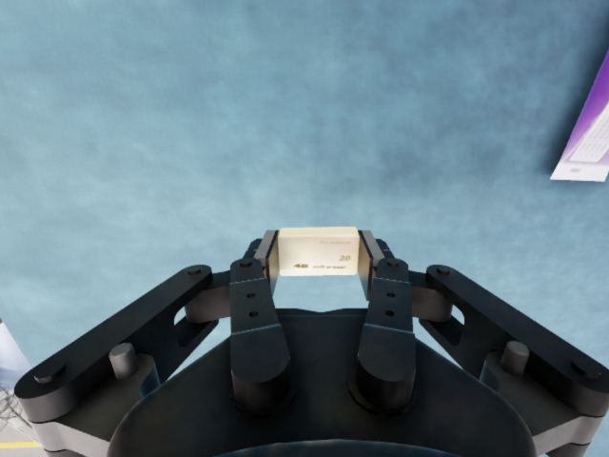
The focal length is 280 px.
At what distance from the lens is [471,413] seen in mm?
54

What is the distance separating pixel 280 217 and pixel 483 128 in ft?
0.573

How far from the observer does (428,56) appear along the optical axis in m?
0.189

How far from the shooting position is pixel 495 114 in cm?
20.0

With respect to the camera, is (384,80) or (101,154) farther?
(101,154)

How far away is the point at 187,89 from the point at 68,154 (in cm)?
10.8

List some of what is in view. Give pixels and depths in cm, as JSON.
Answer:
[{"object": "small cream eraser block", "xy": [311, 258], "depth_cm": 15.0}]

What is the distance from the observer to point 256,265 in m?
0.112

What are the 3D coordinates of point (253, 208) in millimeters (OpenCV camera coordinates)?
(-41, -17, 236)

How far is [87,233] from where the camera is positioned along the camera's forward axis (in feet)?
0.819

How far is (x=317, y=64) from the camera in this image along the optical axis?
19.4 centimetres

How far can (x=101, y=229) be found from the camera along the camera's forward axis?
248mm

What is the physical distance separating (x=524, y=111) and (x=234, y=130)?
0.718 feet

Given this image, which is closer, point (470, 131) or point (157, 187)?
point (470, 131)

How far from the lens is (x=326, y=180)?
224 millimetres

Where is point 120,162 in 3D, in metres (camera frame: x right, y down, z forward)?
(-0.141, -0.052, 0.225)

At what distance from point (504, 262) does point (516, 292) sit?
40 millimetres

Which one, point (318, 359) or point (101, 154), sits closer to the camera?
point (318, 359)
